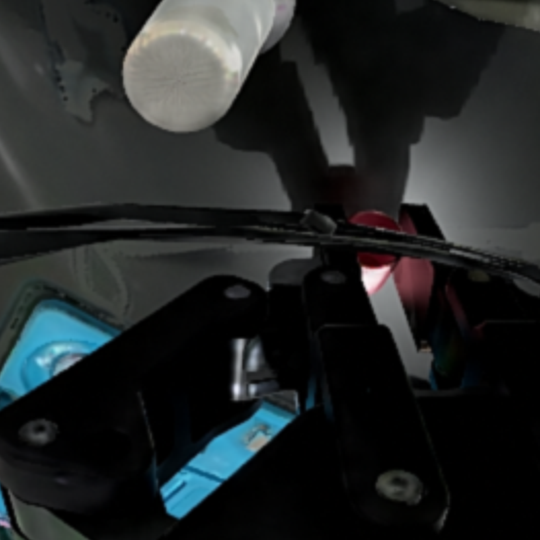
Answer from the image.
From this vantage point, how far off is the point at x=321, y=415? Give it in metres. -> 0.095 metres
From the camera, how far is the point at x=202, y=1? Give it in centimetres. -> 7.1 centimetres
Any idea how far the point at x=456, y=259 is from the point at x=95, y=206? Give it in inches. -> 2.1 inches
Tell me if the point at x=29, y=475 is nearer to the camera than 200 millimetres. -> yes
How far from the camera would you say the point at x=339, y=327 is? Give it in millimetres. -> 104 millimetres
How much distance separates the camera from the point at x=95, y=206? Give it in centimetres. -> 7.9 centimetres
